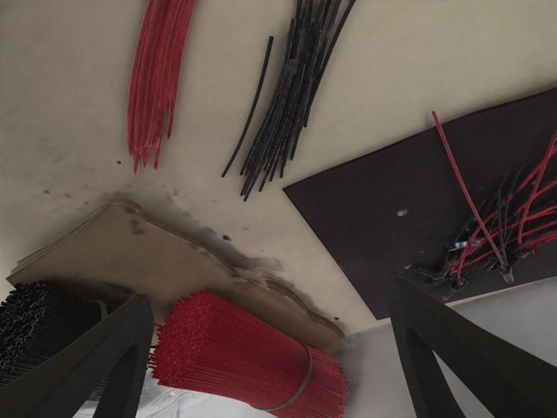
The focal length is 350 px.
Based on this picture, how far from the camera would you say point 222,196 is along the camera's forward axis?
15.2cm

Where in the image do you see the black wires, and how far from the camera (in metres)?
(294, 127), 0.122 metres

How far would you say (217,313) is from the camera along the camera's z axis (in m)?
0.173

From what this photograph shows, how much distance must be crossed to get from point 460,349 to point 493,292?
0.604 feet

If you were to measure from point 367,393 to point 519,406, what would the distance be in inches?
8.40

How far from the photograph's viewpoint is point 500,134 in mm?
129

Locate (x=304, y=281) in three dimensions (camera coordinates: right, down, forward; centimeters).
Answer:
(1.6, 4.3, 20.6)

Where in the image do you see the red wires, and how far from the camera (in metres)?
(164,49), 0.100 metres

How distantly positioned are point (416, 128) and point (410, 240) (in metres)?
0.069

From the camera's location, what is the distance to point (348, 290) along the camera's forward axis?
216 mm

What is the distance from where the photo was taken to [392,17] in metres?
0.101

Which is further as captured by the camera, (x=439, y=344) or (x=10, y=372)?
(x=10, y=372)

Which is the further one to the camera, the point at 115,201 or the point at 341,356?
the point at 341,356

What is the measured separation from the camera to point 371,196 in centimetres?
15.3

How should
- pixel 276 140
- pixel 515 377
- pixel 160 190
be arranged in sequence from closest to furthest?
pixel 515 377 → pixel 276 140 → pixel 160 190

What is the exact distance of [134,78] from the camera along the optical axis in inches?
4.27

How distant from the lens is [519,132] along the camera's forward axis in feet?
0.420

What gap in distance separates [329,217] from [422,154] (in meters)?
0.049

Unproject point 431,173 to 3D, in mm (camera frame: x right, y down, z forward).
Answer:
(64, -15, 144)
